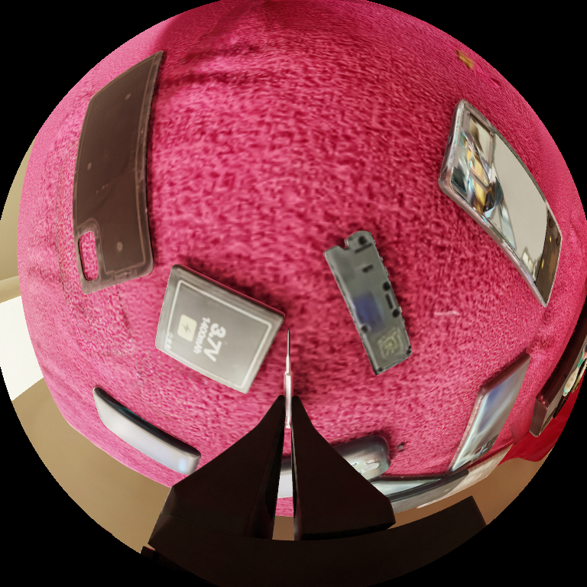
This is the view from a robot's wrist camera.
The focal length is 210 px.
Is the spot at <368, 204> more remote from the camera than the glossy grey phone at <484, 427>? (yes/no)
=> no
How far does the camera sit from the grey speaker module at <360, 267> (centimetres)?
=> 7.9
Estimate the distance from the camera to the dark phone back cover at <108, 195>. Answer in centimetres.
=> 7.2
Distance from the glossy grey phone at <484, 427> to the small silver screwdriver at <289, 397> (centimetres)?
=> 19.6
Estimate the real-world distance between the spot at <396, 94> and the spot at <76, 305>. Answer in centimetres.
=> 23.7
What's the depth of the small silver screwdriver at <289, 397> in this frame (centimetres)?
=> 9.2
